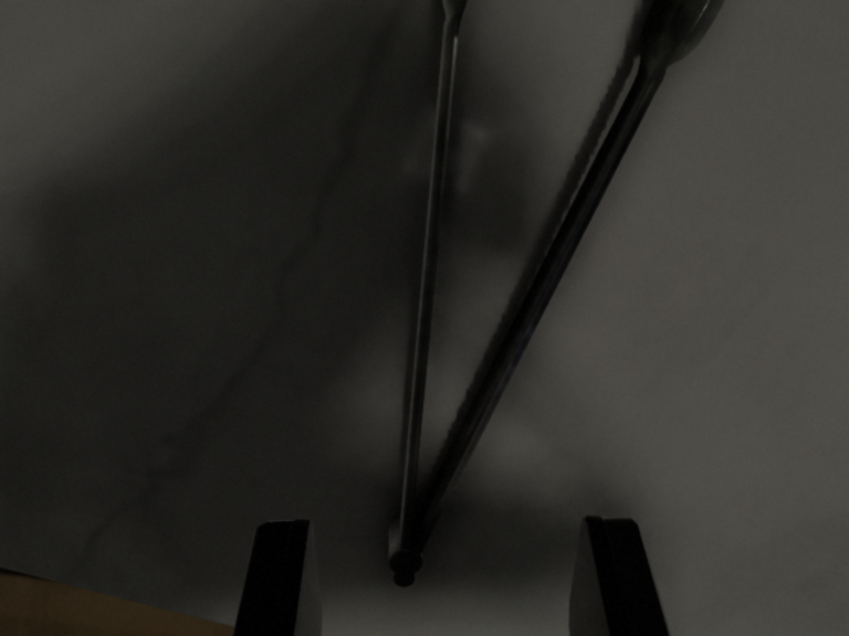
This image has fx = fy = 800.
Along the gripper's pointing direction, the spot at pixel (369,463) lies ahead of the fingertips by 0.135 m.
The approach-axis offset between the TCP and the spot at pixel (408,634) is 0.115 m.
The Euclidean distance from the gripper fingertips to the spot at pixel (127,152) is 0.186 m.
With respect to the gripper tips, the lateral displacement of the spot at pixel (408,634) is 0.009 m to the left.
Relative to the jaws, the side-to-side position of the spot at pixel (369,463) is 0.022 m to the left.
